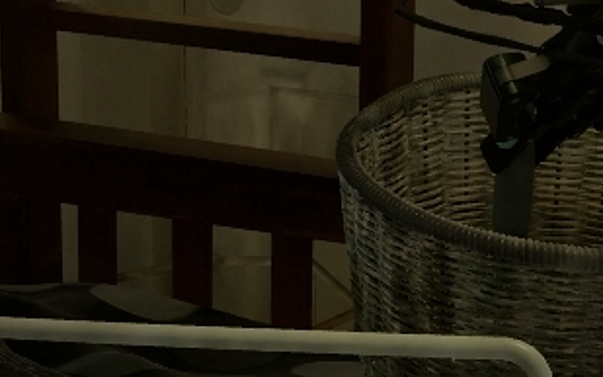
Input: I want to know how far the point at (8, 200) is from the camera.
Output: Close to 1.59 metres.
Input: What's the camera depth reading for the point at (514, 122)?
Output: Roughly 0.90 metres from the viewpoint.
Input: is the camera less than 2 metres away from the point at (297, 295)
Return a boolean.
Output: True
